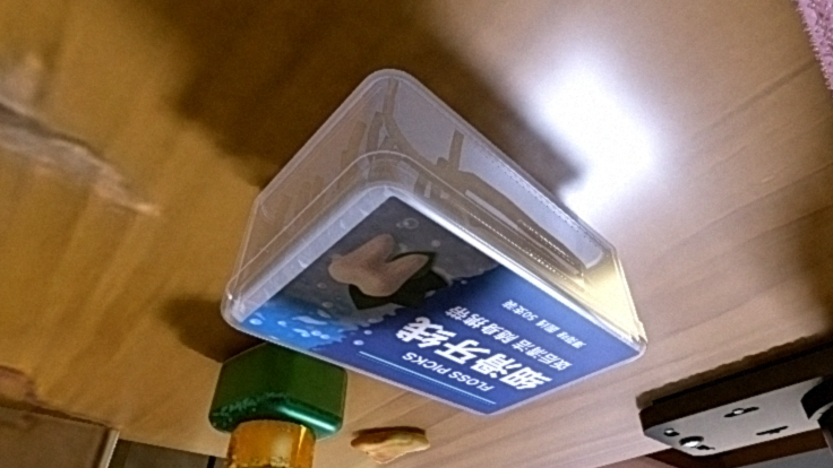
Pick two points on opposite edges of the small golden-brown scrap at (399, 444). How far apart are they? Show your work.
Real size ≈ 3.6 cm
Edges: (362, 451), (428, 439)
Size in pixels = √((428 − 362)² + (451 − 439)²) = 67 px
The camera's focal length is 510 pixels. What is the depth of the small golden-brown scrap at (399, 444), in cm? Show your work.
Distance = focal length × real size ÷ size in pixels = 510 × 3.6 ÷ 67 = 27.4 cm
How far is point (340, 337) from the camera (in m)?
0.12
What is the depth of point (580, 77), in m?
0.10
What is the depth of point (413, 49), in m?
0.10
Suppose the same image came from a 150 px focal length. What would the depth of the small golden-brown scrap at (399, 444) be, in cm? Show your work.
Distance = focal length × real size ÷ size in pixels = 150 × 3.6 ÷ 67 = 8.1 cm
